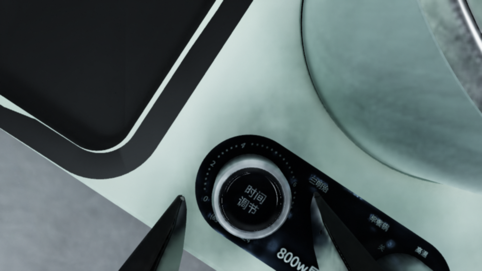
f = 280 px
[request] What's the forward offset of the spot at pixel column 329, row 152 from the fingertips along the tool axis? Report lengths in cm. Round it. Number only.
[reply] 3
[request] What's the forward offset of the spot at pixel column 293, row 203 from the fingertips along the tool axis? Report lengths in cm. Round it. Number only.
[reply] 1
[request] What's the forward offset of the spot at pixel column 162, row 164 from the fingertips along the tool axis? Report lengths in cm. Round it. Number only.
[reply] 2
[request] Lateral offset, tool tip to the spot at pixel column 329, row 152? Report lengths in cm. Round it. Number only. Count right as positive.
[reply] 4
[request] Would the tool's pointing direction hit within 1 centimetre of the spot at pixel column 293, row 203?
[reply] no
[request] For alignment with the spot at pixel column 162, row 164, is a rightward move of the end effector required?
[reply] no
